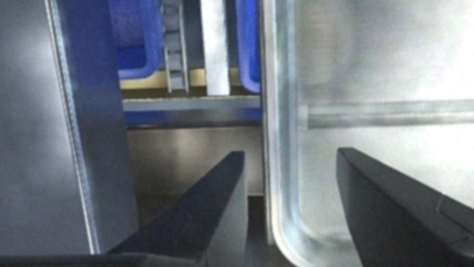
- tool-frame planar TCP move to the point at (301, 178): Right by 0.2 inches / down by 0.6 inches.
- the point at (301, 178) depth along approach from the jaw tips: 0.7 inches.
